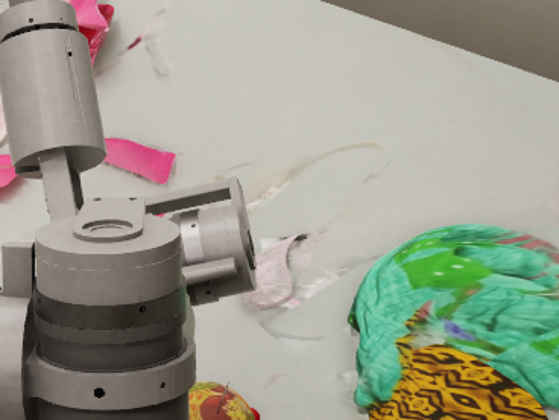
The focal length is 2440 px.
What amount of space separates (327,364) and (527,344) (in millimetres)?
182

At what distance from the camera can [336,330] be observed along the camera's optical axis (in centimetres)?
225.3

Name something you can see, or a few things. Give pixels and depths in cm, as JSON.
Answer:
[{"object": "green patterned cloth", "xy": [512, 289], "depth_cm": 225.0}, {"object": "orange black patterned cloth", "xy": [423, 419], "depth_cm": 217.6}]

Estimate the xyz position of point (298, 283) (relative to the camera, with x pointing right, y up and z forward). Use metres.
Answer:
(0.018, -0.069, 2.284)

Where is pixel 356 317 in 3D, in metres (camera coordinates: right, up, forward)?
(0.070, -0.098, 2.241)

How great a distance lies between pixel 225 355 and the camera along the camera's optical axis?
2.23 metres

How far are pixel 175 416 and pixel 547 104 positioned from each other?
1.12 meters

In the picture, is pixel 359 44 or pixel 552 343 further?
pixel 359 44

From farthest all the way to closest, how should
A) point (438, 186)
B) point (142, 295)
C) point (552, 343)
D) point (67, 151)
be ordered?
point (438, 186)
point (552, 343)
point (67, 151)
point (142, 295)

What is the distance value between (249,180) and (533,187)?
27.7 cm

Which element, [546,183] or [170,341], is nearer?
[170,341]

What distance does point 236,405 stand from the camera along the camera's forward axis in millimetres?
2122

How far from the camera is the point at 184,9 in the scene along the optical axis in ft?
8.20

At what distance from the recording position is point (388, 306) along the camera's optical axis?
223.0 cm

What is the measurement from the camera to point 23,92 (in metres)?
1.81

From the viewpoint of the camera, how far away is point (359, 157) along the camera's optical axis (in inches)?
94.09

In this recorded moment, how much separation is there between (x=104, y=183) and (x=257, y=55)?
0.23 metres

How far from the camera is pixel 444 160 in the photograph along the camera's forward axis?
2.40m
